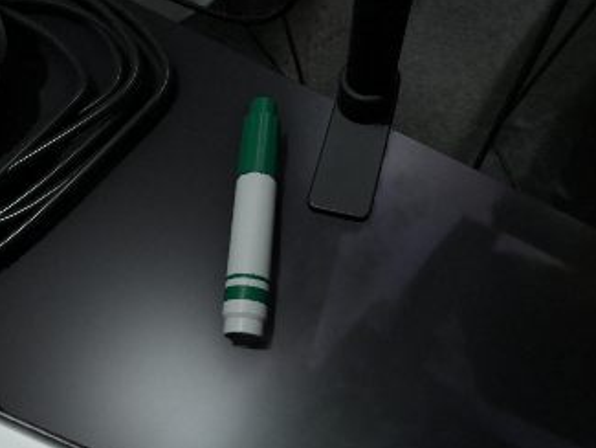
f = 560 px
Input: the marker at (248,246) or the black cable coil at (66,0) nearer to camera
Answer in a sentence.
Output: Comparing the marker at (248,246) with the black cable coil at (66,0), the nearer to the camera is the marker.
Input: quick check: the surface at (386,281) or the surface at (556,89) closer to cam? Answer in a sentence.
Output: When the surface at (386,281) and the surface at (556,89) are compared by distance to the camera, the closer is the surface at (386,281).
Input: Tell me how far into the scene the surface at (211,248) sits, measured from the camera. (Unit: inches) Answer in a sentence.
Output: From where the picture was taken, the surface at (211,248) is about 9.9 inches away.
Input: Estimate the distance from the camera to the surface at (314,76). (Unit: inches) Tell me briefly.
Output: The surface at (314,76) sits 53.2 inches from the camera.
Input: Please report the distance between the lens and the surface at (33,103). (Unit: inches) Use a full sentence.
Output: The distance from the camera to the surface at (33,103) comes out to 11.3 inches.
Input: Please estimate how far the black cable coil at (66,0) lies from the marker at (248,246). (Unit: inches) Answer in a sentence.
Output: The actual distance between the black cable coil at (66,0) and the marker at (248,246) is close to 7.6 inches.
